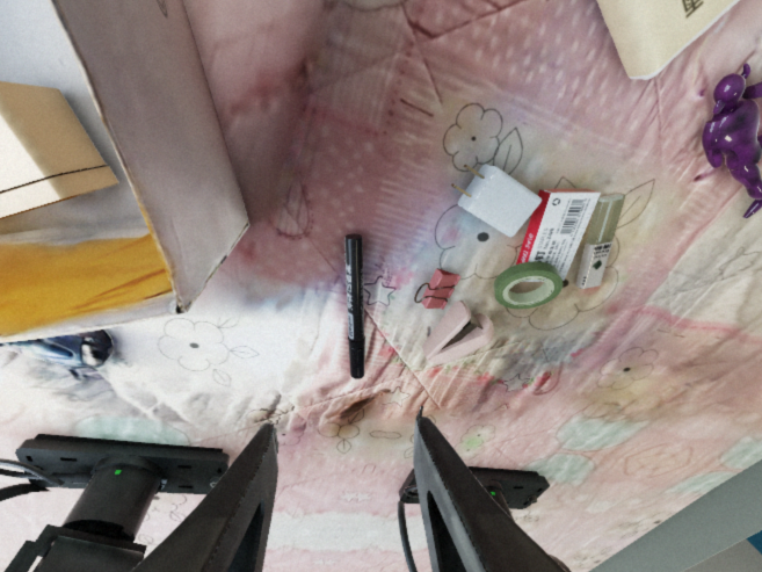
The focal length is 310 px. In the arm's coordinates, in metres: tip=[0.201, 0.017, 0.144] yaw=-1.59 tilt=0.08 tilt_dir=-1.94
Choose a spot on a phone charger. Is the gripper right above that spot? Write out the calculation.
Phone charger: at (486, 198)
Where the gripper would land: (332, 248)
Gap right in the image ≈ 0.102 m
Gap up in the image ≈ 0.040 m
Image right, in the arm's axes = (cos(yaw), sin(yaw)) = (cos(-1.59), sin(-1.59)) = (-0.019, -1.000)
Image up, in the arm's axes = (-sin(yaw), cos(yaw)) = (1.000, -0.019)
Move = gap right × image right + gap up × image up = 0.102 × (-0.019, -1.000) + 0.040 × (1.000, -0.019) = (0.038, -0.103) m
New position = tip + move = (0.201, 0.017) + (0.038, -0.103) = (0.239, -0.086) m
Distance to move = √(0.038² + (-0.103)²) = 0.110 m
Lined up (within 0.02 m)? 0.110 ≥ 0.02, so no
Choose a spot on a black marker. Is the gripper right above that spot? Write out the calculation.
Black marker: at (354, 274)
Where the gripper would land: (332, 248)
Gap right in the image ≈ 0.015 m
Gap up in the image ≈ -0.016 m
Image right, in the arm's axes = (cos(yaw), sin(yaw)) = (cos(-1.59), sin(-1.59)) = (-0.019, -1.000)
Image up, in the arm's axes = (-sin(yaw), cos(yaw)) = (1.000, -0.019)
Move = gap right × image right + gap up × image up = 0.015 × (-0.019, -1.000) + (-0.016) × (1.000, -0.019) = (-0.016, -0.015) m
New position = tip + move = (0.201, 0.017) + (-0.016, -0.015) = (0.185, 0.002) m
Distance to move = √((-0.016)² + (-0.015)²) = 0.022 m
Lined up (within 0.02 m)? 0.022 ≥ 0.02, so no
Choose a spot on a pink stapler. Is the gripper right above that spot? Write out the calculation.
Pink stapler: at (459, 339)
Where the gripper would land: (332, 248)
Gap right in the image ≈ 0.107 m
Gap up in the image ≈ -0.078 m
Image right, in the arm's axes = (cos(yaw), sin(yaw)) = (cos(-1.59), sin(-1.59)) = (-0.019, -1.000)
Image up, in the arm's axes = (-sin(yaw), cos(yaw)) = (1.000, -0.019)
Move = gap right × image right + gap up × image up = 0.107 × (-0.019, -1.000) + (-0.078) × (1.000, -0.019) = (-0.080, -0.106) m
New position = tip + move = (0.201, 0.017) + (-0.080, -0.106) = (0.121, -0.089) m
Distance to move = √((-0.080)² + (-0.106)²) = 0.133 m
Lined up (within 0.02 m)? 0.133 ≥ 0.02, so no
